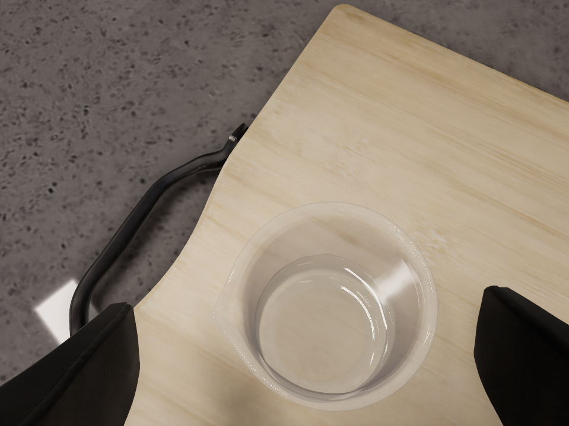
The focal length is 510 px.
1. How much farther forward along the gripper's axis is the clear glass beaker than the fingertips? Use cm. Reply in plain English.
Still 2.5 centimeters.
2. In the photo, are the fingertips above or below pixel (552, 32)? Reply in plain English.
The fingertips appear below pixel (552, 32) in the photo.
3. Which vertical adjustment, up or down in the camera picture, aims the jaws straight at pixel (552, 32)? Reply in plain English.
Go up to aim at pixel (552, 32).
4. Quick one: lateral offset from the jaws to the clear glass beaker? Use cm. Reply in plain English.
About 1.1 centimeters right.
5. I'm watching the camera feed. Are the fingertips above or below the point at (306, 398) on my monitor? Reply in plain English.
The fingertips appear above the point at (306, 398) in the photo.
